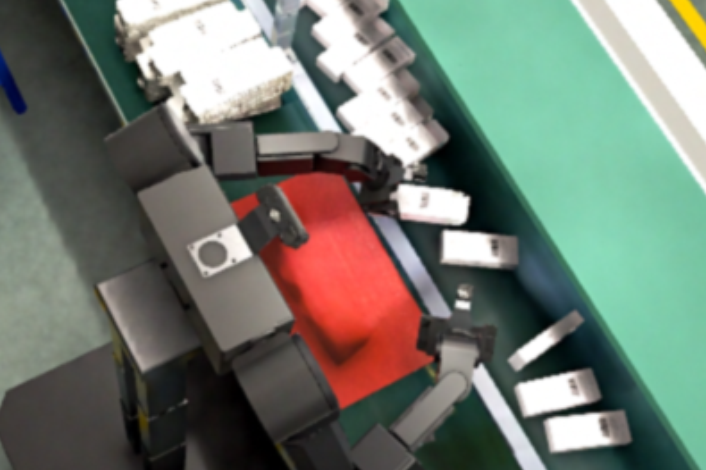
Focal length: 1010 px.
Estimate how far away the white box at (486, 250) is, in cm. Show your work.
Actual size ≈ 16.2 cm
Edge pixels: (440, 246), (517, 253)
Size in pixels = √((517 − 440)² + (253 − 246)²) = 77 px
Distance = focal length × actual size / size in pixels = 1010 × 16.2 / 77 = 212.5 cm
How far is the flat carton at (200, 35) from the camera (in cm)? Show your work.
Actual size ≈ 22.5 cm
Edge pixels: (152, 58), (249, 13)
Size in pixels = √((249 − 152)² + (58 − 13)²) = 107 px
Distance = focal length × actual size / size in pixels = 1010 × 22.5 / 107 = 212.4 cm
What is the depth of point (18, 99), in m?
2.873
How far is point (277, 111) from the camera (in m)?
2.160
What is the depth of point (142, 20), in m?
2.036
